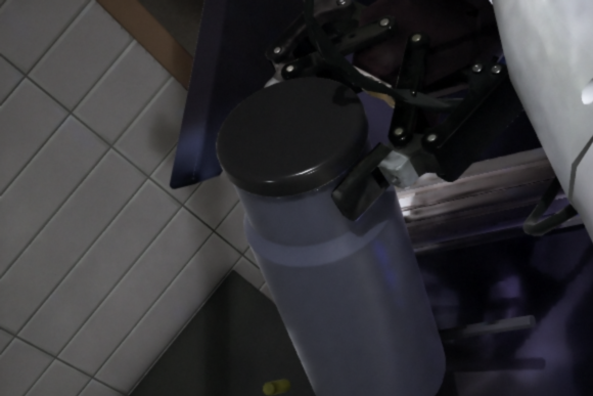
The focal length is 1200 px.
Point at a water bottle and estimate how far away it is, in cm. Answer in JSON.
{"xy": [326, 267], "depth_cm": 61.2}
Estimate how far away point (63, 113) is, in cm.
121.9
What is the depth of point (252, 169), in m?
0.58
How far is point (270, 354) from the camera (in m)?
1.44
